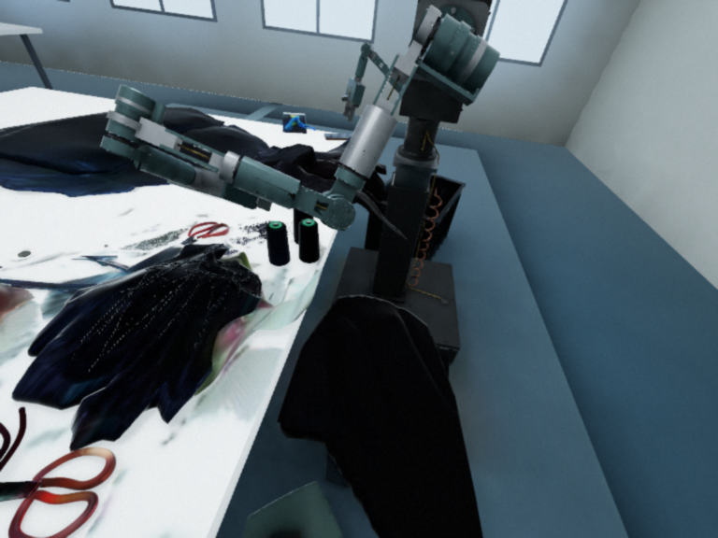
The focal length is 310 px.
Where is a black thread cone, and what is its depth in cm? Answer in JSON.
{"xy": [280, 258], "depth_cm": 76.9}
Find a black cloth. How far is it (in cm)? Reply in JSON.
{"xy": [370, 355], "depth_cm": 91.3}
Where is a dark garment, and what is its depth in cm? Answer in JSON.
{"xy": [116, 184], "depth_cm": 101.1}
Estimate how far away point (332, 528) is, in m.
0.811
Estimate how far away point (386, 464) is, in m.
0.729
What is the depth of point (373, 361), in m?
0.900
